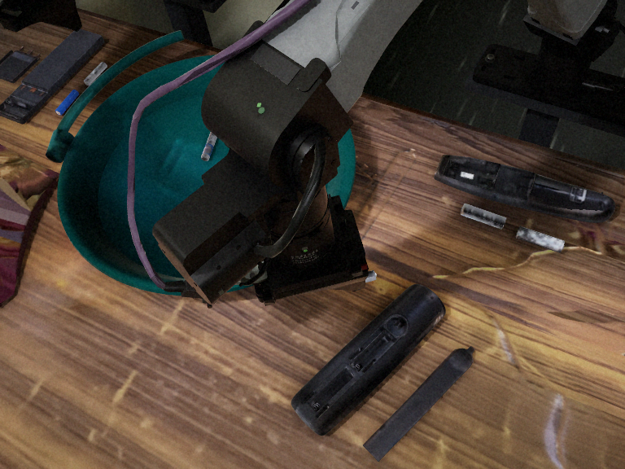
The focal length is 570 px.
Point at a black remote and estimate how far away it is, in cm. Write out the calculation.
Position in the image: (376, 345)
Opposite edges: (303, 421), (436, 294)
Span in pixels = √((436 − 303)² + (421 − 294)²) = 184 px
Physical span ≈ 18.3 cm
Distance from the camera = focal length × physical span ÷ span in pixels = 570 × 18.3 ÷ 184 = 56.7 cm
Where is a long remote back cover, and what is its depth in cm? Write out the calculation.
Position in the image: (395, 422)
Opposite edges: (371, 453), (472, 347)
Span in pixels = √((472 − 371)² + (453 − 347)²) = 146 px
Physical span ≈ 14.5 cm
Distance from the camera = focal length × physical span ÷ span in pixels = 570 × 14.5 ÷ 146 = 56.6 cm
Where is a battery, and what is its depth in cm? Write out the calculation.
Position in the image: (531, 234)
Opposite edges: (517, 232), (563, 247)
Span in pixels = √((563 − 517)² + (247 − 232)²) = 48 px
Physical span ≈ 4.9 cm
Distance from the camera = focal length × physical span ÷ span in pixels = 570 × 4.9 ÷ 48 = 58.2 cm
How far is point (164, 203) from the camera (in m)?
0.693
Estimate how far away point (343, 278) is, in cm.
49.8
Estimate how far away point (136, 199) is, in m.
0.699
